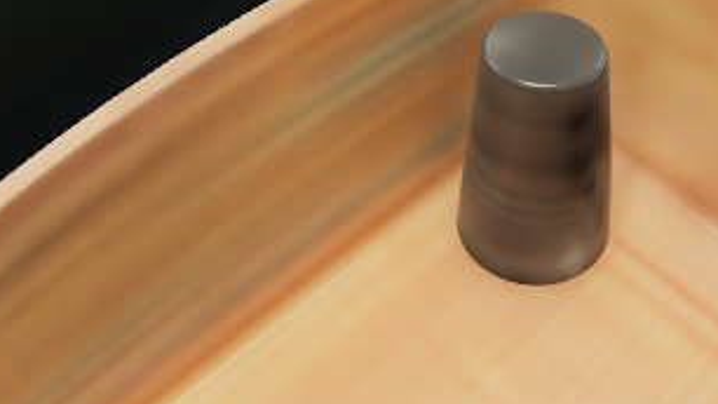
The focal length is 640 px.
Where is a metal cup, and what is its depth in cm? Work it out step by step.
Location: (531, 179)
Edge pixels: (467, 143), (611, 154)
Size in the image = √((611 − 467)² + (154 − 143)²) = 144 px
Real size ≈ 5.8 cm
Depth = focal length × real size ÷ size in the image = 640 × 5.8 ÷ 144 = 25.8 cm
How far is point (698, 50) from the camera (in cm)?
25.1
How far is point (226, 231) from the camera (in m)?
0.245
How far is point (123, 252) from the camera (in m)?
0.215
